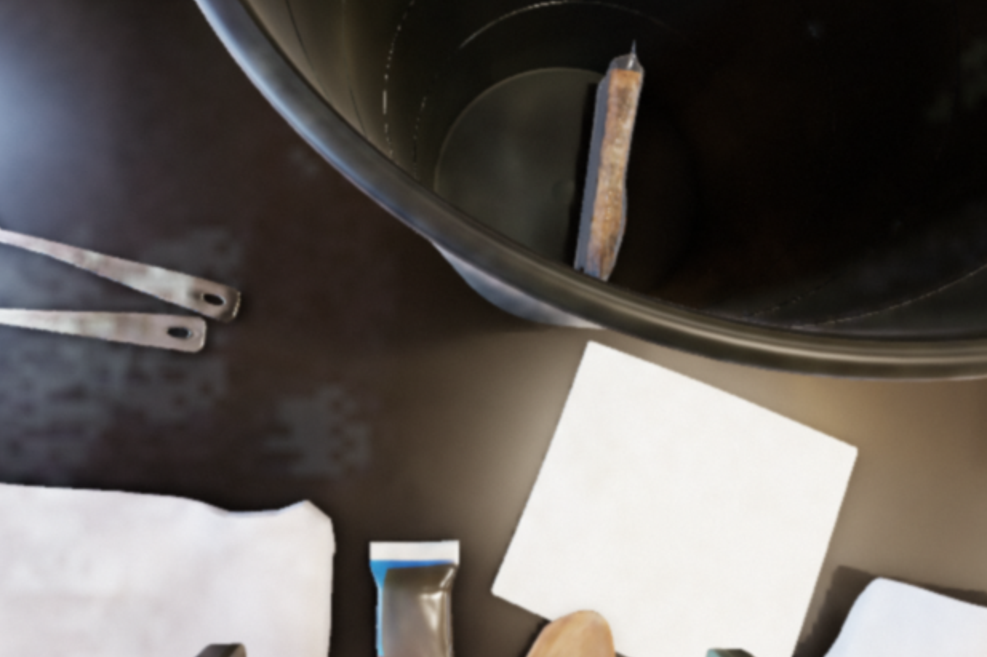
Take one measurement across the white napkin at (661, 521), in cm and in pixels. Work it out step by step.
Actual size ~ 16.7 cm
Opposite edges: (539, 474), (815, 582)
Apparent size = sqrt((815 - 539)**2 + (582 - 474)**2) = 296 px
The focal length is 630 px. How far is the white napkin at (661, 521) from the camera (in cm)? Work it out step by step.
Depth = focal length * actual size / apparent size = 630 * 16.7 / 296 = 35.5 cm
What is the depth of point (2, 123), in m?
0.391
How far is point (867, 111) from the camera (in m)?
0.265
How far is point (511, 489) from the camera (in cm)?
36.4
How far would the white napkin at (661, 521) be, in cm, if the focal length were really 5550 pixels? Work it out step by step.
Depth = focal length * actual size / apparent size = 5550 * 16.7 / 296 = 313.1 cm
